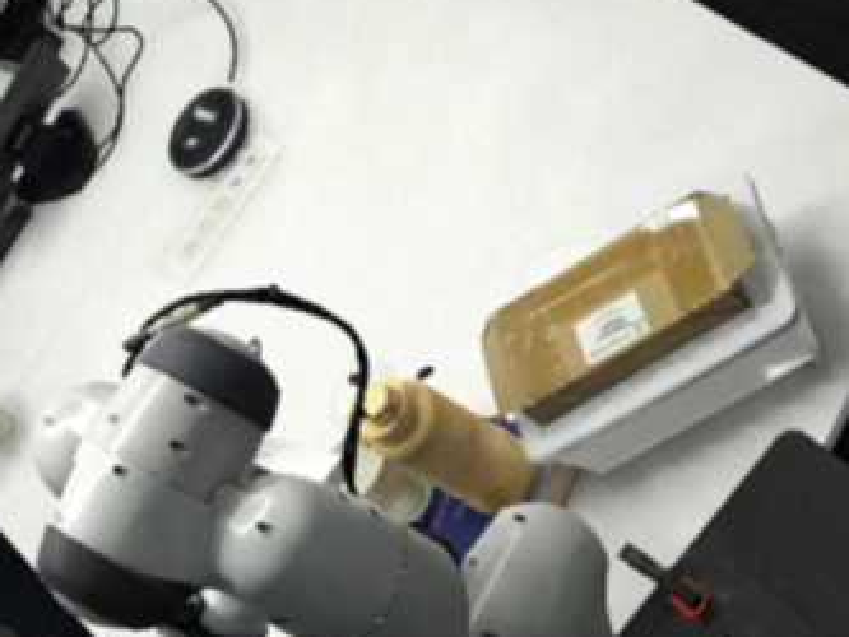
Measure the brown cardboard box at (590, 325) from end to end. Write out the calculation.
Actual span ≈ 31.5 cm
Opposite edges: (489, 384), (746, 236)
Span in the image = √((746 - 489)² + (384 - 236)²) = 297 px
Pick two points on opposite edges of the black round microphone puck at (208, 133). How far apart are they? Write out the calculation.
Actual span ≈ 13.9 cm
Opposite edges: (188, 175), (231, 89)
Span in the image = √((231 - 188)² + (175 - 89)²) = 96 px
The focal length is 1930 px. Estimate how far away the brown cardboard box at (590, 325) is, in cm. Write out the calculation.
Distance = focal length × actual span / span in the image = 1930 × 31.5 / 297 = 204.7 cm
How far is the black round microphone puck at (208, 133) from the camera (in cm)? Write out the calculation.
Distance = focal length × actual span / span in the image = 1930 × 13.9 / 96 = 279.4 cm
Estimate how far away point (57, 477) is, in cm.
138.5
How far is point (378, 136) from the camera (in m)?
2.584
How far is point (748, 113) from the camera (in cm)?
220.6
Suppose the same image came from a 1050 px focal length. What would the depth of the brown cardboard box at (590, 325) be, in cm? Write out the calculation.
Distance = focal length × actual span / span in the image = 1050 × 31.5 / 297 = 111.4 cm
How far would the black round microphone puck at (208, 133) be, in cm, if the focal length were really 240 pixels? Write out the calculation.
Distance = focal length × actual span / span in the image = 240 × 13.9 / 96 = 34.8 cm
